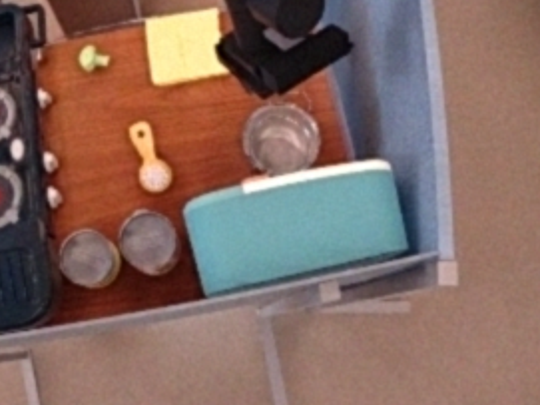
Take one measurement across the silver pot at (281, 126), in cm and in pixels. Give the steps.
Real size ≈ 9.9 cm
Opposite edges: (247, 156), (315, 121)
Size in the image = √((315 − 247)² + (156 − 121)²) = 76 px
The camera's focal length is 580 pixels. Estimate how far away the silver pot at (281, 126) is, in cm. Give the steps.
Distance from the camera = focal length × real size / size in the image = 580 × 9.9 / 76 = 75.6 cm
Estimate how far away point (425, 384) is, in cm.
140.3
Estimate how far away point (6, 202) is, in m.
0.681
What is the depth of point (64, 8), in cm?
109.8
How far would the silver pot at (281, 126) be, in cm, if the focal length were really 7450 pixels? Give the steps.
Distance from the camera = focal length × real size / size in the image = 7450 × 9.9 / 76 = 970.5 cm
